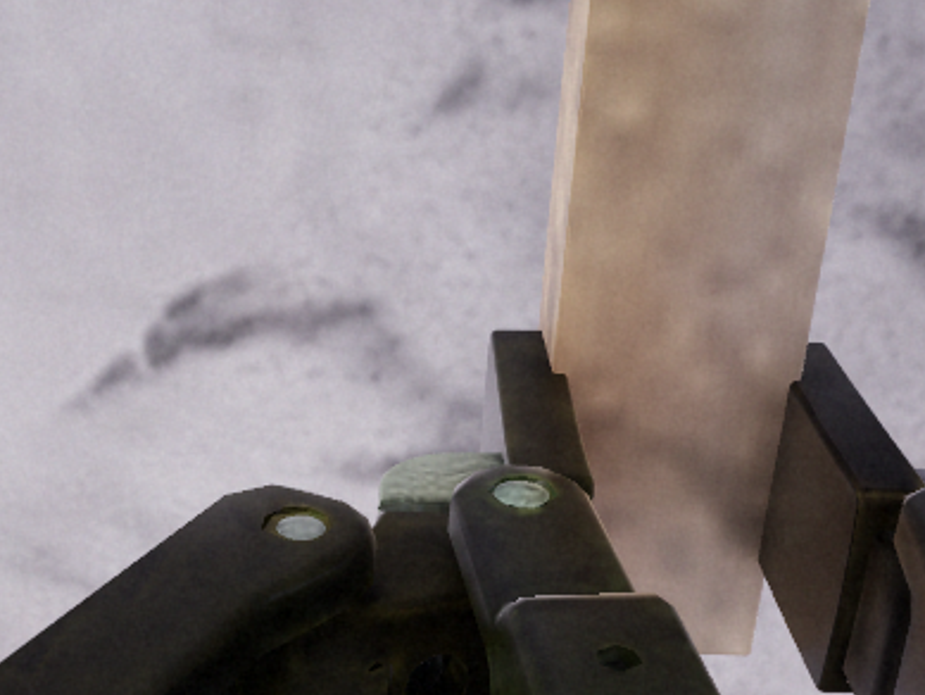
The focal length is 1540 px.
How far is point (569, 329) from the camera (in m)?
0.152
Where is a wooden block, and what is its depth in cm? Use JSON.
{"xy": [688, 174], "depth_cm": 14.5}
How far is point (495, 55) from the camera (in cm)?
23.8
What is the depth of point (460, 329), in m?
0.260
